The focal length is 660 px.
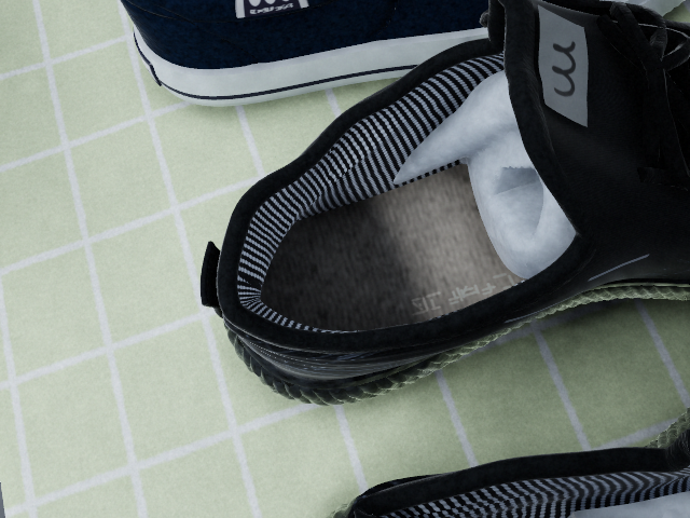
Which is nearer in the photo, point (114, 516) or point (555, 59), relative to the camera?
point (555, 59)

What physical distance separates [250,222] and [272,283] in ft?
0.210

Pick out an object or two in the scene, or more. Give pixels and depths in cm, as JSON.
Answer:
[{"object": "black sneaker", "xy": [543, 155], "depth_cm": 14.5}]

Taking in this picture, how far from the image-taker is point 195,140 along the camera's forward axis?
285mm

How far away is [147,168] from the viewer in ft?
0.928

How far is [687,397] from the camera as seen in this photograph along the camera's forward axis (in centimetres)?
23.4

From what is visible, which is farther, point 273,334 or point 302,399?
point 302,399

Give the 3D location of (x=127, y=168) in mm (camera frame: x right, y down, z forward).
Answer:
(-94, -39, 284)

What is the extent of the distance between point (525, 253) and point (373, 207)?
63 millimetres

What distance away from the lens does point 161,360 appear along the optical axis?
0.256m

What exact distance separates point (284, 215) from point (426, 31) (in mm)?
119

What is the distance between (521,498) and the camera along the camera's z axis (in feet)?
0.543

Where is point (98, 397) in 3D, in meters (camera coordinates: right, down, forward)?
(-0.095, 0.053, 0.253)

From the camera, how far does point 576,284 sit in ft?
0.581

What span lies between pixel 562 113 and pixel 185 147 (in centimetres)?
17.7

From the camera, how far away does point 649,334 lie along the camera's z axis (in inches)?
9.53

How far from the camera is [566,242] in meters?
0.183
